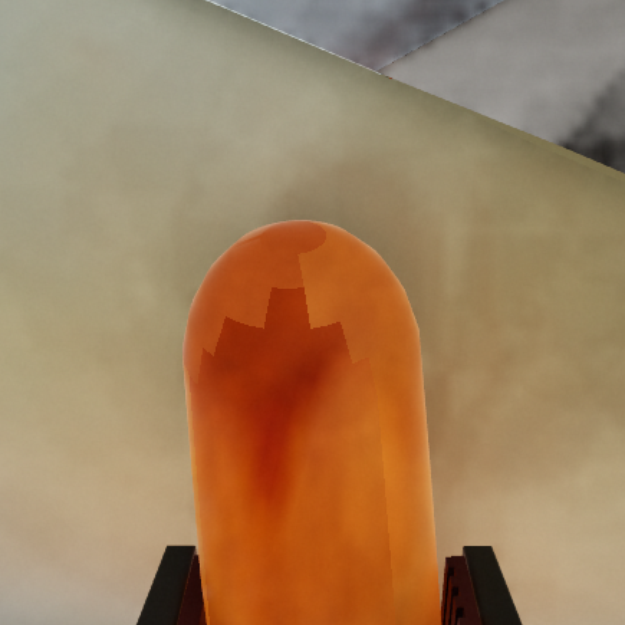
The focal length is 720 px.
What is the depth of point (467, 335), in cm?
11.9
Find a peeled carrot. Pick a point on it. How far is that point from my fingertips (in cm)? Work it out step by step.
Where the fingertips would meet: at (329, 608), depth ≈ 11.9 cm
Peeled carrot: at (290, 538), depth ≈ 8.3 cm
Forward = object depth - fingertip depth = 8.3 - 11.9 = -3.6 cm
Right of the fingertips ≈ -0.4 cm
Down from the fingertips ≈ -2.2 cm
Distance = √(forward² + right² + down²) = √((-3.6)² + (-0.4)² + (-2.2)²) = 4.2 cm
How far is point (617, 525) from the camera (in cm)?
15.0
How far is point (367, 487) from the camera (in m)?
0.081
